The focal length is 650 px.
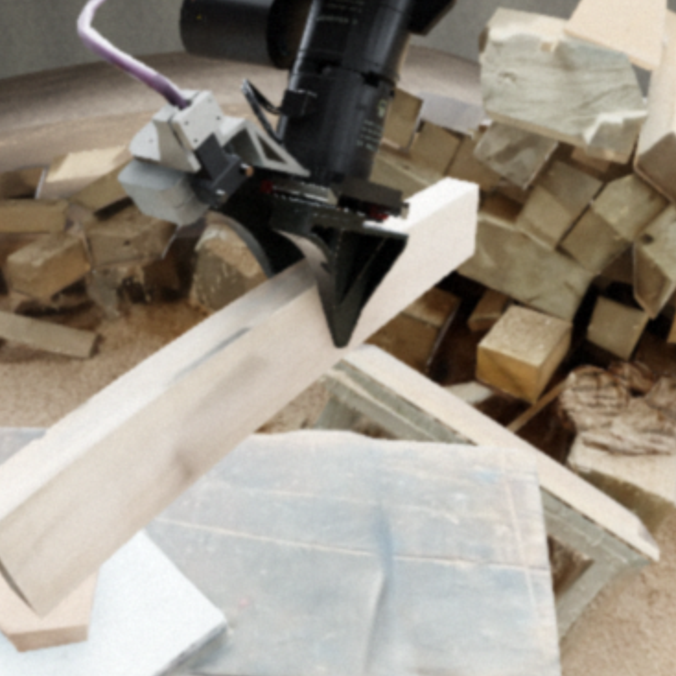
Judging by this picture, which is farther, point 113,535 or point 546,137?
point 546,137

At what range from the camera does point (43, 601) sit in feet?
0.825

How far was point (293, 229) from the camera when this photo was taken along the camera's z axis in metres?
0.299

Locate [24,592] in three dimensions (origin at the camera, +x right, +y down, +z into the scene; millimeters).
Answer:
(-138, 103, 241)

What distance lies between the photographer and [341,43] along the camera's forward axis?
0.308m

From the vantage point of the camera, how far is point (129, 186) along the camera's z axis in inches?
10.96

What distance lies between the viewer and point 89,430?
267 millimetres

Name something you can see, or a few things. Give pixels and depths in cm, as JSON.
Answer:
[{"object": "long light brown wooden plank", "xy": [54, 520], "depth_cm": 24.9}, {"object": "wood block", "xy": [630, 8], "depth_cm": 60.9}]

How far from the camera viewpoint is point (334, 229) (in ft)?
1.077

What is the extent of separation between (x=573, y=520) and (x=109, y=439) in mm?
635

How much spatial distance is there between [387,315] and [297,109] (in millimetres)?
170

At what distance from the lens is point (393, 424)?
2.677 feet

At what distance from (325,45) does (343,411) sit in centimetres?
60.1

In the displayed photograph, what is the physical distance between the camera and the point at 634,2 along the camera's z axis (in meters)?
0.605

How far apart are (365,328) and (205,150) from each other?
194 millimetres

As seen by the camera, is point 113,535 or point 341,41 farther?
point 341,41

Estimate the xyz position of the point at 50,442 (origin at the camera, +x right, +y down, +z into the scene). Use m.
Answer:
(-0.126, 0.042, 0.261)

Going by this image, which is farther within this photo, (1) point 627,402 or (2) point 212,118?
(1) point 627,402
